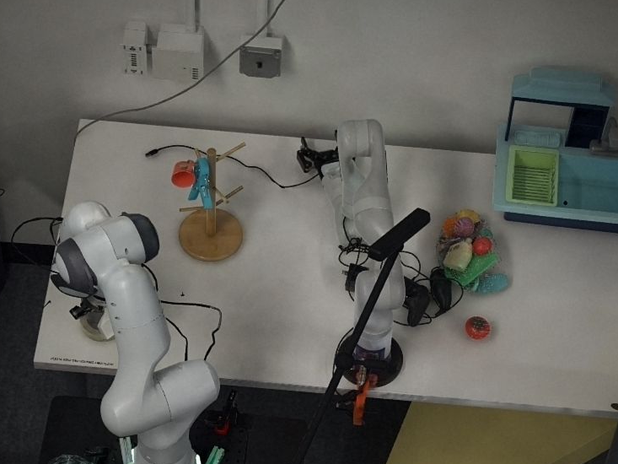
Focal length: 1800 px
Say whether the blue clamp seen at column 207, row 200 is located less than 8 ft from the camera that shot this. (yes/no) no
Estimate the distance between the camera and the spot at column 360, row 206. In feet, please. 13.8 ft
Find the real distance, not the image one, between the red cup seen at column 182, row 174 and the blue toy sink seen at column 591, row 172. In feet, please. 3.6 ft
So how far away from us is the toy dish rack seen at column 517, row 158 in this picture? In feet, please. 15.3 ft
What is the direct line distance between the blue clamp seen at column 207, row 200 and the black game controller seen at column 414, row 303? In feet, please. 1.9 ft
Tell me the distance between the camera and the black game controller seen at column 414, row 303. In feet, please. 14.5 ft
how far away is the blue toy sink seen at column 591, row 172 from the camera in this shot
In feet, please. 15.4 ft
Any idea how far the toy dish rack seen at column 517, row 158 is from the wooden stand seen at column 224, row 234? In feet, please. 2.6 ft
